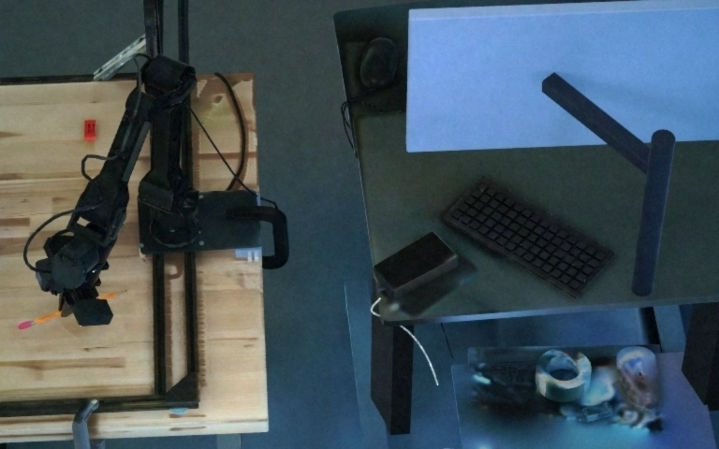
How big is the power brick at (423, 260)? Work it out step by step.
True size ≈ 13.8 cm
Endpoints: (379, 285), (449, 246)
Apparent size = sqrt((449 - 379)^2 + (285 - 246)^2) = 80 px
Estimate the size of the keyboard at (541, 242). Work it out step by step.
True size ≈ 27.5 cm
Endpoints: (463, 196), (595, 275)
Apparent size = sqrt((595 - 463)^2 + (275 - 196)^2) = 154 px
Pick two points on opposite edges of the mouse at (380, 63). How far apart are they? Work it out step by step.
True size ≈ 6.6 cm
Endpoints: (361, 60), (396, 66)
Apparent size = sqrt((396 - 361)^2 + (66 - 60)^2) = 36 px
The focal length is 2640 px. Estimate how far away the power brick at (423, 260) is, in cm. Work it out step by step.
Depth = focal length * true size / apparent size = 2640 * 13.8 / 80 = 455.4 cm
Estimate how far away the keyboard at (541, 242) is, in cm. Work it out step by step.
Depth = focal length * true size / apparent size = 2640 * 27.5 / 154 = 471.4 cm
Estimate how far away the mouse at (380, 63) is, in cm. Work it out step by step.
Depth = focal length * true size / apparent size = 2640 * 6.6 / 36 = 484.0 cm
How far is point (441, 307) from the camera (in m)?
4.457
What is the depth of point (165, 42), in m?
6.092
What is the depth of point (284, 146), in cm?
590.5
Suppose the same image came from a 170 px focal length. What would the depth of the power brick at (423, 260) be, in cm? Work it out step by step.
Depth = focal length * true size / apparent size = 170 * 13.8 / 80 = 29.3 cm
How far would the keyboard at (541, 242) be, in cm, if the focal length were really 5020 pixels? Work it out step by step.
Depth = focal length * true size / apparent size = 5020 * 27.5 / 154 = 896.4 cm
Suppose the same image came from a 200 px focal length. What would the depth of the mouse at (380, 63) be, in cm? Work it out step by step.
Depth = focal length * true size / apparent size = 200 * 6.6 / 36 = 36.7 cm
